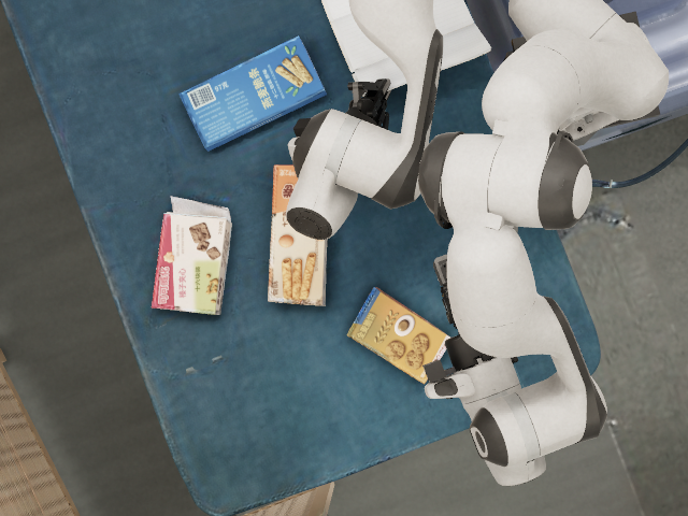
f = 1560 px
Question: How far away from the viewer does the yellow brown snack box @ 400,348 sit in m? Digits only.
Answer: 2.47

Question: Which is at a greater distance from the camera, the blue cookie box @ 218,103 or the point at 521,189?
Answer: blue cookie box @ 218,103

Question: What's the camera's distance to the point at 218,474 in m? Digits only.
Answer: 2.48

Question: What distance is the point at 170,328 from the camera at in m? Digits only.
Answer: 2.50

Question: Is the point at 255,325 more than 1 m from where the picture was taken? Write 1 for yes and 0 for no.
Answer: 1

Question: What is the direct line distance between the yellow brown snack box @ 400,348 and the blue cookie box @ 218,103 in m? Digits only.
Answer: 0.49

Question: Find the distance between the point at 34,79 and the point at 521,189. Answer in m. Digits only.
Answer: 0.99

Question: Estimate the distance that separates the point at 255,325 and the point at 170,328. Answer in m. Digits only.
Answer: 0.14

